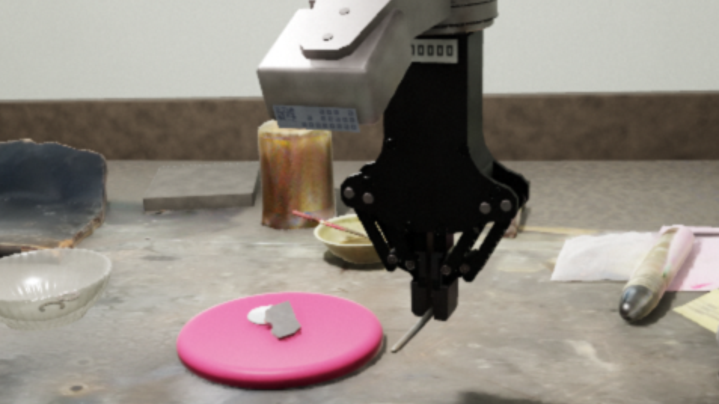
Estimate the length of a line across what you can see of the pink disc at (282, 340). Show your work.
True span ≈ 12.1 cm
Endpoints: (176, 340), (382, 340)
Apparent span = 382 - 176 = 206 px
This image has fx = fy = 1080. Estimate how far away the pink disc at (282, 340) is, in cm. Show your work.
Distance from the camera = focal length · true span / apparent span = 1080 · 12.1 / 206 = 63.4 cm
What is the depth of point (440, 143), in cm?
51.4
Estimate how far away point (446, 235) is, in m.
0.538
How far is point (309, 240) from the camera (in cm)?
82.5
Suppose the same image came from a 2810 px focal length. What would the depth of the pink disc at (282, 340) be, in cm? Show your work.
Distance from the camera = focal length · true span / apparent span = 2810 · 12.1 / 206 = 165.1 cm
